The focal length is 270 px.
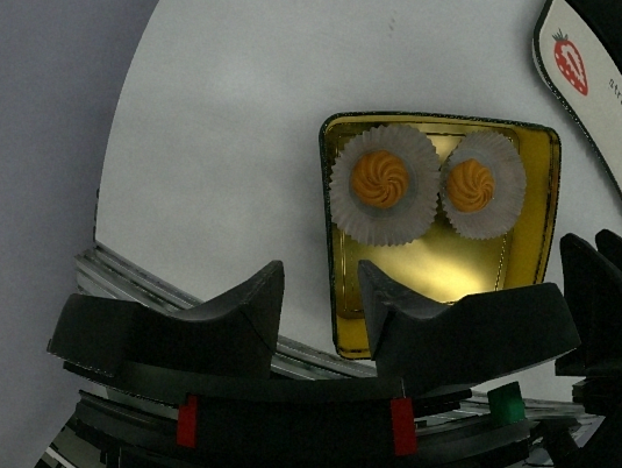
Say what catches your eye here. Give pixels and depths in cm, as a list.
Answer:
- orange cookie (466, 196): 18.1 cm
- paper cup (488, 143): 17.2 cm

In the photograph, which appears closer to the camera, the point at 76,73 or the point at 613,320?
the point at 613,320

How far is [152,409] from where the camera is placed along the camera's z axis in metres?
0.337

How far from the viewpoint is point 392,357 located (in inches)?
3.28

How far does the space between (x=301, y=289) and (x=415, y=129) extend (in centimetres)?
15.9

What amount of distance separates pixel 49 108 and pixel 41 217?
0.111m

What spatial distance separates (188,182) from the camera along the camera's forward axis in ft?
0.709

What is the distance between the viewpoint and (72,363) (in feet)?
0.104

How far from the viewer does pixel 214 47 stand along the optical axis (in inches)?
7.03

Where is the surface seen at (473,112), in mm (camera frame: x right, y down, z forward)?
(130, -98, 178)

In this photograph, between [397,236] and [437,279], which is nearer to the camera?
[397,236]

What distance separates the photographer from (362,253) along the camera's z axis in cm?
22.1

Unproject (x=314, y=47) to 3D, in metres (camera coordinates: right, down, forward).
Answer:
(0.001, -0.141, 0.175)

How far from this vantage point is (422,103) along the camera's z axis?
181mm

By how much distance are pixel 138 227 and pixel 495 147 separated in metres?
0.323

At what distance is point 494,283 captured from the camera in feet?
0.724

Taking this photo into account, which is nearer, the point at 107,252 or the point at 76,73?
the point at 76,73

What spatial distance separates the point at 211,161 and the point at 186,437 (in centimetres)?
21.2
